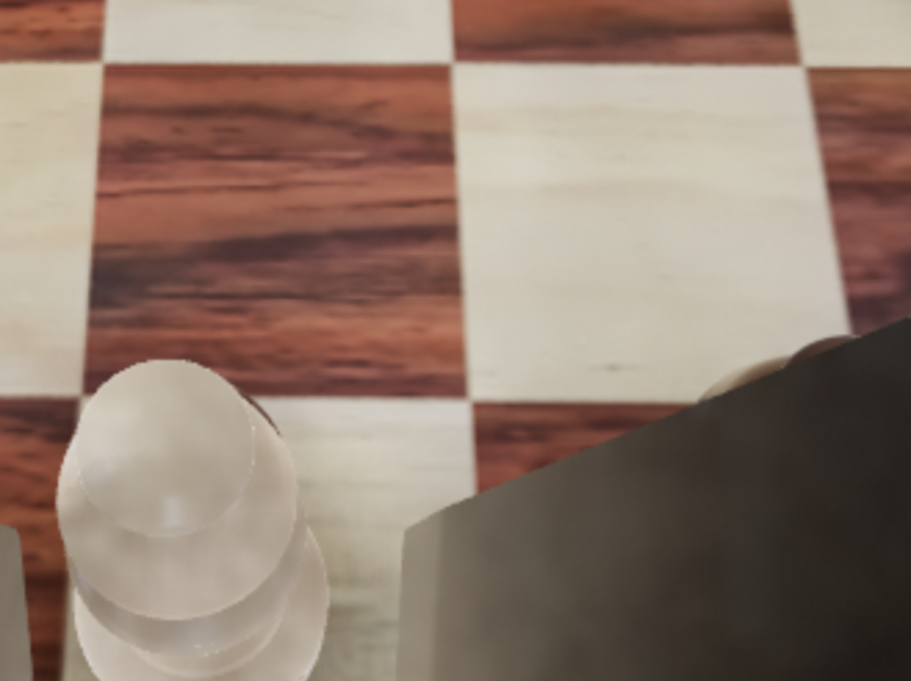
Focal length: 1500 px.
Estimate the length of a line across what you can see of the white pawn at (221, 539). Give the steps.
Physical size ≈ 1.4 cm
Opposite edges: (72, 577), (303, 519)
Apparent size = sqrt((303 - 72)^2 + (577 - 519)^2) = 238 px
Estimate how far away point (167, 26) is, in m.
0.132
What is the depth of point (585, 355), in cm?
11.8
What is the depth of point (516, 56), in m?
0.130
